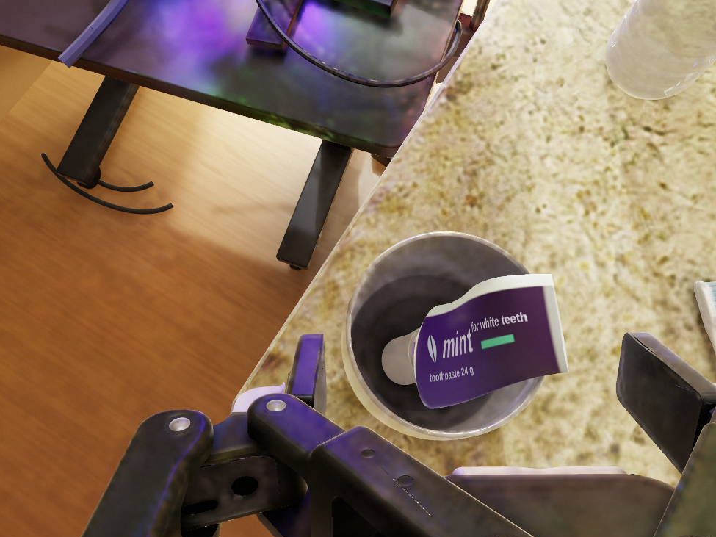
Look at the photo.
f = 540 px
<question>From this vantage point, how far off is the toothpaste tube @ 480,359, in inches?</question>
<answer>8.4 in</answer>
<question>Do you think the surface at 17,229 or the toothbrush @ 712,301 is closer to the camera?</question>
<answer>The toothbrush @ 712,301</answer>
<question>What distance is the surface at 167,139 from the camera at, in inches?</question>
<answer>50.8 in</answer>
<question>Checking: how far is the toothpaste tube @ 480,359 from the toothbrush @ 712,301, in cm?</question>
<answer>17.9 cm</answer>
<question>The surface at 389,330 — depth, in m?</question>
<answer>0.309 m</answer>
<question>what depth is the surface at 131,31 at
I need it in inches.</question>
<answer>19.6 in</answer>
